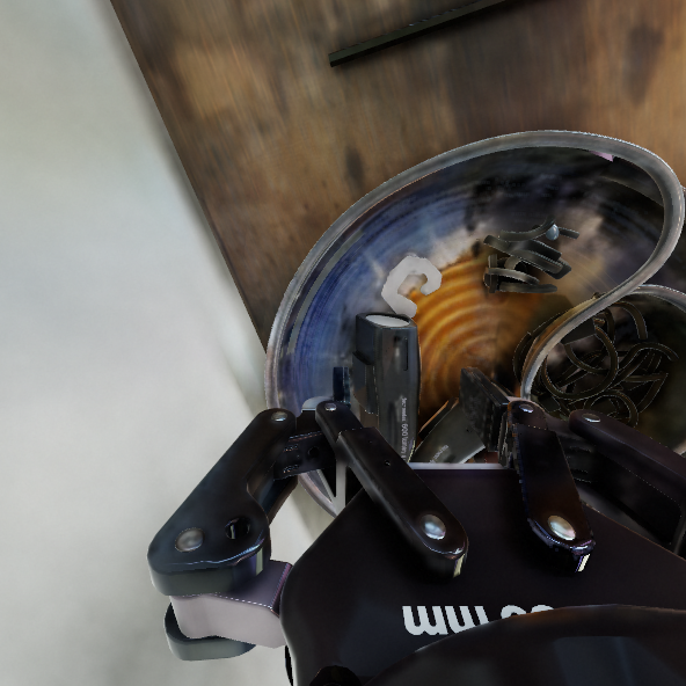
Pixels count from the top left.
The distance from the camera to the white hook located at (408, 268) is 8 inches.
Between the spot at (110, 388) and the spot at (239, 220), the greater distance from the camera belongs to the spot at (239, 220).
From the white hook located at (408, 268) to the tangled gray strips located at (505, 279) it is 2 inches.
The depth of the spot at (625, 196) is 7 inches.
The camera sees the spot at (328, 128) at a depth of 8 inches.
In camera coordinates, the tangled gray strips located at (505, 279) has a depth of 8 inches.
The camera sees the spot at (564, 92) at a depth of 7 inches.
